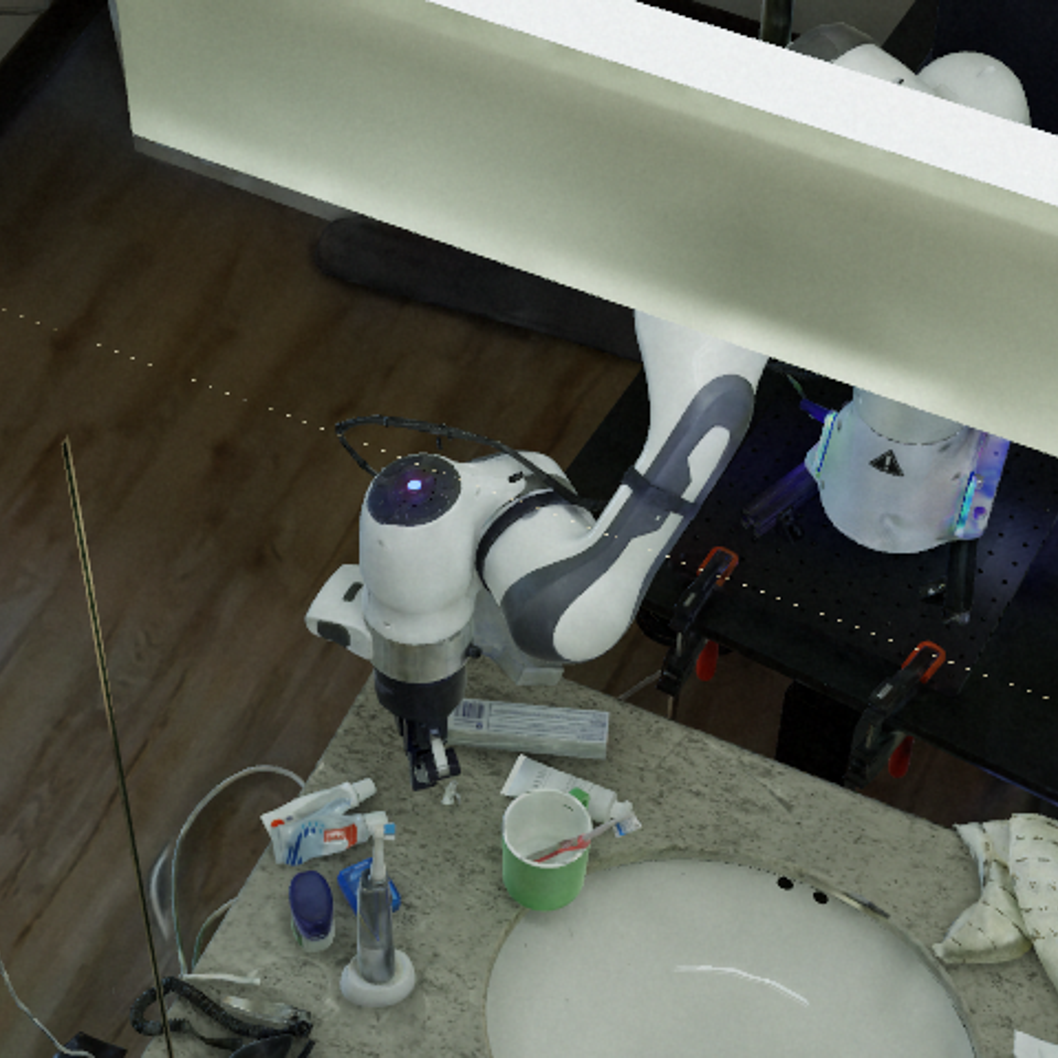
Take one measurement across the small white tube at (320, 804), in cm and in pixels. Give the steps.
Physical span: about 8.5 cm
Edges: (263, 822), (356, 793)
Span in the image = sqrt((356 - 263)^2 + (822 - 793)^2) = 97 px
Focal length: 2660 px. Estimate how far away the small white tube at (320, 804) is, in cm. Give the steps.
Distance = focal length * physical span / span in the image = 2660 * 8.5 / 97 = 233.1 cm
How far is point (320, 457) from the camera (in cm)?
367.5
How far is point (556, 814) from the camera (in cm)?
227.4
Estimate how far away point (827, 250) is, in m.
1.045
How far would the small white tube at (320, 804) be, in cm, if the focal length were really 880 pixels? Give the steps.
Distance = focal length * physical span / span in the image = 880 * 8.5 / 97 = 77.1 cm
